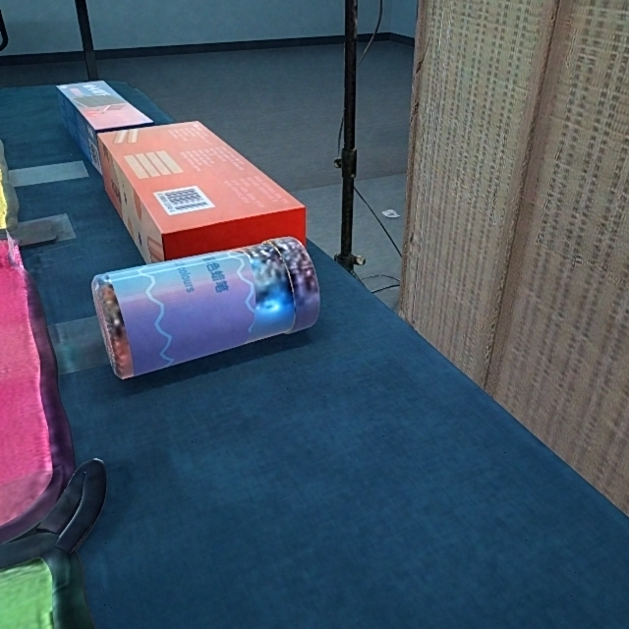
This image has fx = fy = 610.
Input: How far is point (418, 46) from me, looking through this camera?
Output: Approx. 134.3 cm
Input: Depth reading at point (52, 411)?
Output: Approx. 28.4 cm
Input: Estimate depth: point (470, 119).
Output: Approx. 117.8 cm
